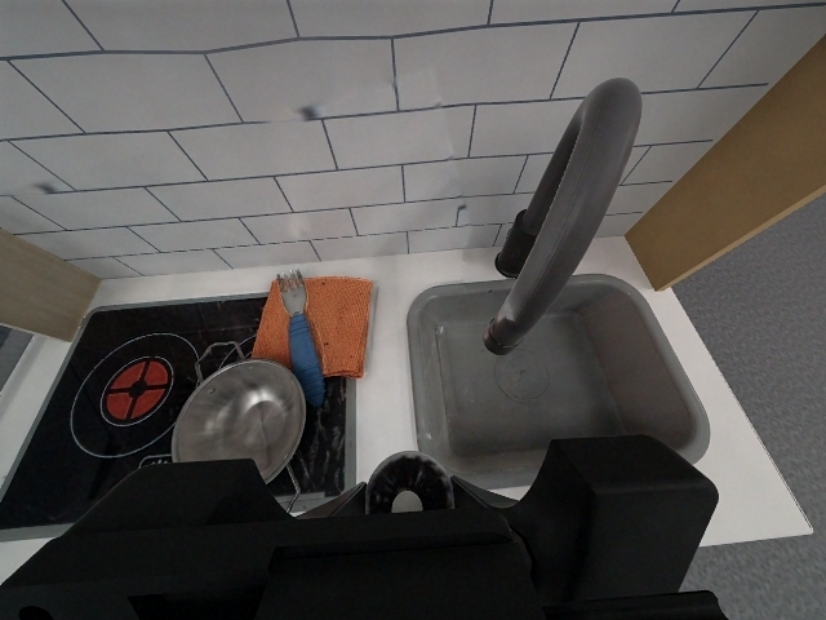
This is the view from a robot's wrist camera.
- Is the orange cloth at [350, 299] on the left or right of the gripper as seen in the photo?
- left
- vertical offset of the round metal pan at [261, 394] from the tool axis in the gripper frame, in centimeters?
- down: 1.3 centimetres
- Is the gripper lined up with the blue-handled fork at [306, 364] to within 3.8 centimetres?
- no
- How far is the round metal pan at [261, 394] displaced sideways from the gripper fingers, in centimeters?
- left: 12.5 centimetres
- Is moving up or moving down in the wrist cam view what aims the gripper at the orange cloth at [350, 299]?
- up
